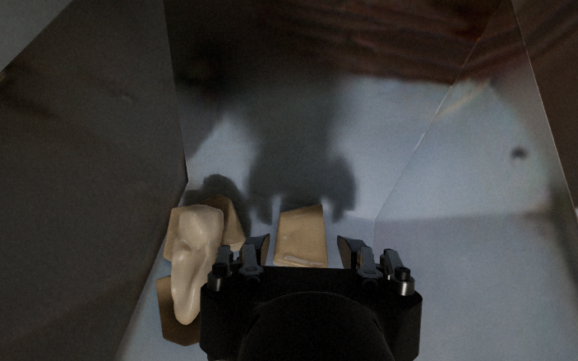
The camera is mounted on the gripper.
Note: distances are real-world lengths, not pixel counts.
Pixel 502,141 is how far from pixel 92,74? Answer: About 29.9 cm
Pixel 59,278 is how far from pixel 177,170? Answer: About 11.4 cm
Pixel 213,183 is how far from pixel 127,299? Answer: About 11.4 cm
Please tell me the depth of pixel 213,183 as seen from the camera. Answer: About 26.8 cm
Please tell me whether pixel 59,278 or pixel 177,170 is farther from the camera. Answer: Pixel 177,170
